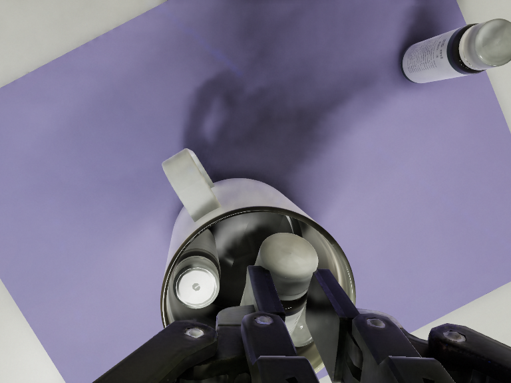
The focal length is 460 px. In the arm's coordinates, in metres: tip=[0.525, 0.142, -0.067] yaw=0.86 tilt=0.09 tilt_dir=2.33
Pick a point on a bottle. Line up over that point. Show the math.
Bottle: at (438, 54)
Where the gripper would land: (274, 271)
Offset right in the image ≈ 0.090 m
Offset up in the image ≈ 0.100 m
Image right, in the arm's axes = (cos(yaw), sin(yaw)) = (cos(0.86), sin(0.86)) = (0.652, 0.758)
Image up, in the arm's axes = (-sin(yaw), cos(yaw)) = (-0.758, 0.652)
Move = offset right × image right + offset up × image up = 0.090 × (0.652, 0.758) + 0.100 × (-0.758, 0.652) = (-0.017, 0.133) m
Target = tip + move = (0.525, 0.142) + (-0.017, 0.133) = (0.508, 0.275) m
Distance to move = √((-0.017)² + 0.133²) = 0.134 m
Already lined up (within 0.02 m)? 0.134 ≥ 0.02, so no
